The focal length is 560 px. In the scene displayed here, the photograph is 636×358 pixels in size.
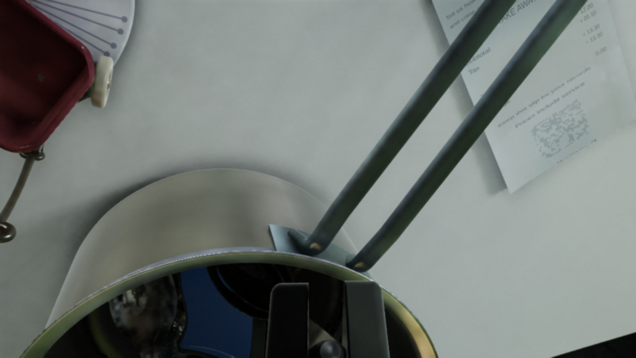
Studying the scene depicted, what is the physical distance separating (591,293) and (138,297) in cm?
28.9

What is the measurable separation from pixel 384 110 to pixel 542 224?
131 mm

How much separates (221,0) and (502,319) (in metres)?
0.264

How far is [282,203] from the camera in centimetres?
24.8

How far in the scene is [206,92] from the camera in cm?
26.6

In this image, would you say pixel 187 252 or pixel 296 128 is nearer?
pixel 187 252

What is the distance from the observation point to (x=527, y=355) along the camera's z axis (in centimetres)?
38.5

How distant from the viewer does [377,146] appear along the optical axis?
0.182 m

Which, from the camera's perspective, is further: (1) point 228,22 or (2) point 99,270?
(1) point 228,22

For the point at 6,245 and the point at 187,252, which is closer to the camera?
the point at 187,252

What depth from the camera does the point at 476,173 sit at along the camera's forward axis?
12.49 inches

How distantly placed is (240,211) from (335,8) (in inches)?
4.23

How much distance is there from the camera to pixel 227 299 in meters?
0.261

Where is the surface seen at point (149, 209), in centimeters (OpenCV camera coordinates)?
(-7.2, 1.3, 23.9)

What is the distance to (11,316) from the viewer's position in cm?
29.0

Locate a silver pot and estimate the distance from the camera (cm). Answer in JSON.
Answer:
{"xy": [129, 237], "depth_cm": 22.2}

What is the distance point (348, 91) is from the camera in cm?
28.1

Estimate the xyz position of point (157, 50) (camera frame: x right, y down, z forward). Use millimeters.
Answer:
(-73, -58, 254)
